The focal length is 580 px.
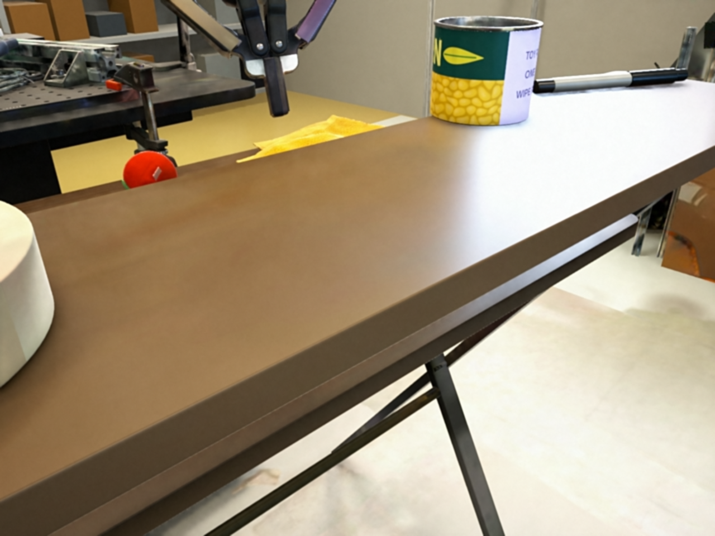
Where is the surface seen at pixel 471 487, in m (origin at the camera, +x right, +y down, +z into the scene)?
(0.167, 0.321, 0.853)

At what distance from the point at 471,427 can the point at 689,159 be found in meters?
1.074

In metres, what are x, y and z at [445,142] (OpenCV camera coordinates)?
(0.049, -0.071, 0.328)

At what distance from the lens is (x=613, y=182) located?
27.2 centimetres

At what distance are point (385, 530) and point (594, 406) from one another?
59.1cm

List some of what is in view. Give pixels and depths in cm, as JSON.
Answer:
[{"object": "corn can", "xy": [468, 70], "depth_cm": 34.4}, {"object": "marker", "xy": [610, 81], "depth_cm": 44.5}]

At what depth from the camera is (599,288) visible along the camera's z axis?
181.4 centimetres

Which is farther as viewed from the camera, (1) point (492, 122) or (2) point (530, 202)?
(1) point (492, 122)

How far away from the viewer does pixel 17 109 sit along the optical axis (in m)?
0.640

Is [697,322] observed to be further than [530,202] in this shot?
Yes

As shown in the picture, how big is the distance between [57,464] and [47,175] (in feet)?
2.265

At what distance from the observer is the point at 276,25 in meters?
0.379

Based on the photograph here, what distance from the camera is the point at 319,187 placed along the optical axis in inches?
10.39

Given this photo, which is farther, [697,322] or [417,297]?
[697,322]

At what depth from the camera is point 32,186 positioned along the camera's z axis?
0.707 metres

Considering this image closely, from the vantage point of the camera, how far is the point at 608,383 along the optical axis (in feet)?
4.648

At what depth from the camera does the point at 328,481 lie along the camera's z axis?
1.166 metres

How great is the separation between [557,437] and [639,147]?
107.4 centimetres
